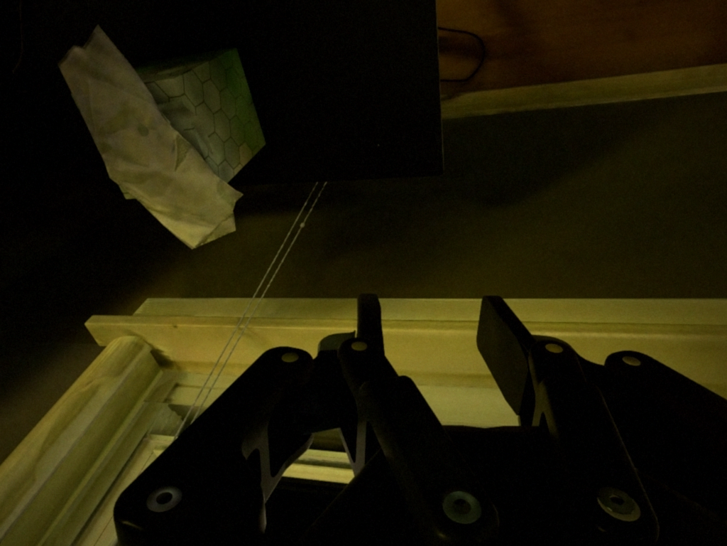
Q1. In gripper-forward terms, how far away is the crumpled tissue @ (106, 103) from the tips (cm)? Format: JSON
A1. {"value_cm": 28.2}

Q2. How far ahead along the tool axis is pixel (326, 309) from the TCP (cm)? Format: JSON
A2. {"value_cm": 31.0}

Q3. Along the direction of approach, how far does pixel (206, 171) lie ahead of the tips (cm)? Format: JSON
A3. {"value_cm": 28.5}

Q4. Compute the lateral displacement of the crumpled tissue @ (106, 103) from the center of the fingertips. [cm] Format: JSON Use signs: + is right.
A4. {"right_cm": -24.5}

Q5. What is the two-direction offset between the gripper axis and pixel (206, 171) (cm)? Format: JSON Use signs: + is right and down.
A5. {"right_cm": -16.5, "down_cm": -1.4}

